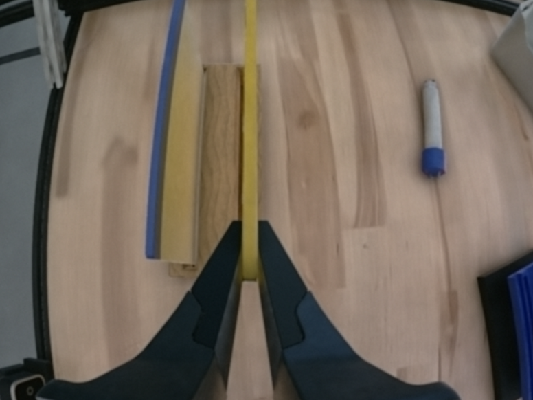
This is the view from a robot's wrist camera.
<question>does the gripper need to shift left to line up with the light grey rod at (431, 115)
Return a boolean.</question>
<answer>false</answer>
<question>find the forward offset of the light grey rod at (431, 115) from the fingertips along the approach axis</question>
<answer>18.6 centimetres</answer>
